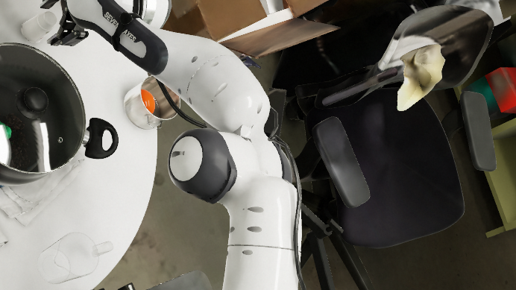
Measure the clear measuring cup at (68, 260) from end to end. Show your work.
True size ≈ 11.1 cm
Edge pixels: (43, 279), (94, 242)
Size in pixels = √((94 - 43)² + (279 - 242)²) = 63 px
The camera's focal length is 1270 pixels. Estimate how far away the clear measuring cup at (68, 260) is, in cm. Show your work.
Distance from the camera = focal length × true size / size in pixels = 1270 × 11.1 / 63 = 223.8 cm
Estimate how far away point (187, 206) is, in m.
3.451
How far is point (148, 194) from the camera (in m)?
2.488
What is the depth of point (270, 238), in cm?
185.9
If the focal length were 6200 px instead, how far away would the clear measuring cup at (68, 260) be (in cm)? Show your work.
Distance from the camera = focal length × true size / size in pixels = 6200 × 11.1 / 63 = 1092.4 cm
